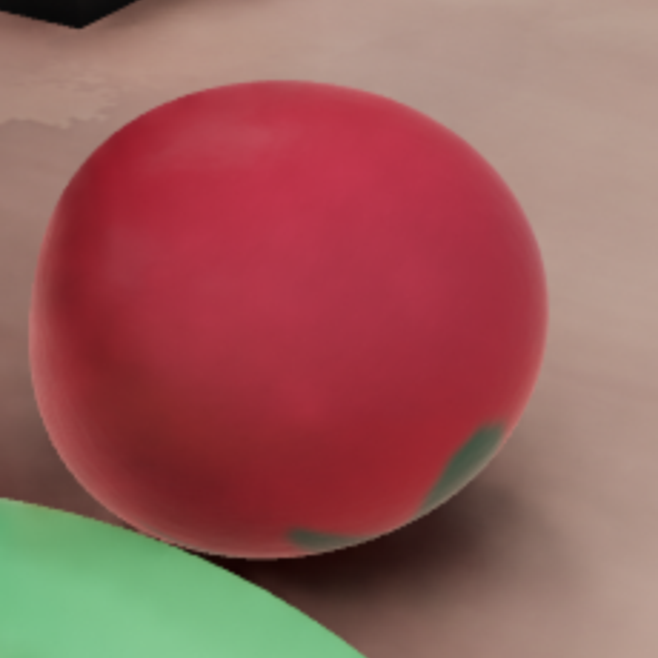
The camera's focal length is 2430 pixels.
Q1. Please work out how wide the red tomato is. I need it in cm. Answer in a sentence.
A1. It measures about 4.9 centimeters.

